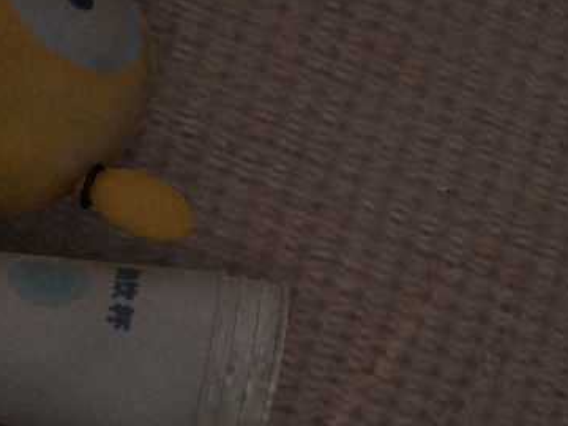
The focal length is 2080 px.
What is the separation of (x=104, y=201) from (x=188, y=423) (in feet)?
0.240

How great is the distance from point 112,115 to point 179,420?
0.315 feet

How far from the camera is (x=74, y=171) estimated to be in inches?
25.12

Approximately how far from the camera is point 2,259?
657 mm

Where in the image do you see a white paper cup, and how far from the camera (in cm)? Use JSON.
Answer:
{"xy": [144, 333], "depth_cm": 64.2}

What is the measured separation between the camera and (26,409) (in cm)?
64.8

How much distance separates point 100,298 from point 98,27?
8.4cm

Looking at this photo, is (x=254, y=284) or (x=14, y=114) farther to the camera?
(x=254, y=284)

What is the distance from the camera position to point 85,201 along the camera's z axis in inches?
25.24

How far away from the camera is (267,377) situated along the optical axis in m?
0.641

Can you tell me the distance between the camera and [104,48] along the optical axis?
0.639 meters

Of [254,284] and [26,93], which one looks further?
[254,284]

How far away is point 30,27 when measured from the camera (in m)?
0.625

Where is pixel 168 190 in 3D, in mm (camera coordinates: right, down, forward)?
(-36, -7, 645)

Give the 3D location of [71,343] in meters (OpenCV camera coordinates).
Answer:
(-0.065, 0.040, 0.640)

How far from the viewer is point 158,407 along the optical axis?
2.101ft
